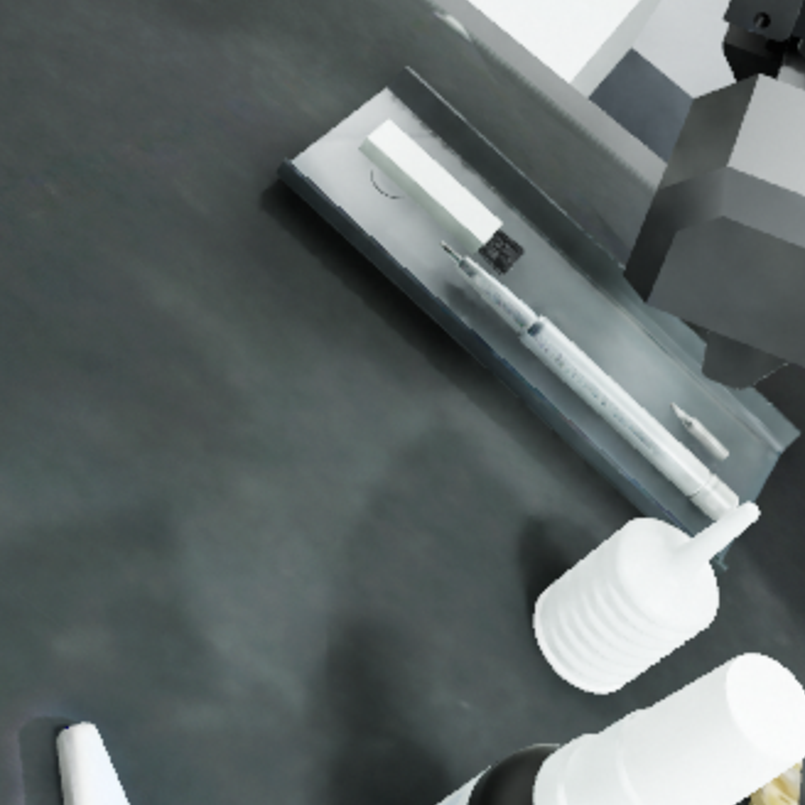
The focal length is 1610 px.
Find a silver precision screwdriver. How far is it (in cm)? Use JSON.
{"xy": [705, 489], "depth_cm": 42.0}
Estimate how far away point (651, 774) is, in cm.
25.4
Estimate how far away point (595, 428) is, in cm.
42.3
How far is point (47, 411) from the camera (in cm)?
33.7
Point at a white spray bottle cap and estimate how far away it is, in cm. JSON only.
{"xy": [712, 747], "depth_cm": 24.5}
